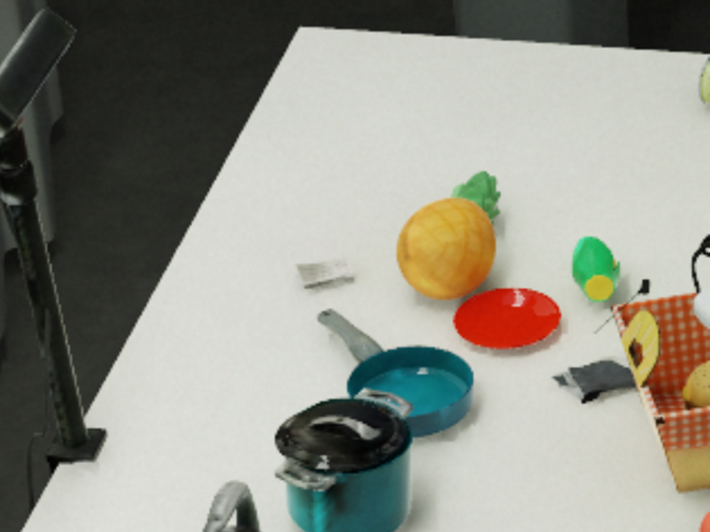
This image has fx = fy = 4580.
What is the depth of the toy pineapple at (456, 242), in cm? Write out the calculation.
Physical span ≈ 9.6 cm
Edge pixels: (403, 276), (492, 221)
Span in the image = sqrt((492 - 403)^2 + (276 - 221)^2) = 105 px
Distance = focal length * physical span / span in the image = 4580 * 9.6 / 105 = 418.7 cm
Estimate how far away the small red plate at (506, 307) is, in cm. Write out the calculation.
Physical span ≈ 9.8 cm
Edge pixels: (453, 318), (560, 318)
Span in the image = 560 - 453 = 107 px
Distance = focal length * physical span / span in the image = 4580 * 9.8 / 107 = 419.5 cm
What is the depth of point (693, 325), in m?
4.016
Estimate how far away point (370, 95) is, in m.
4.541
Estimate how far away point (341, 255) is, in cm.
431.0
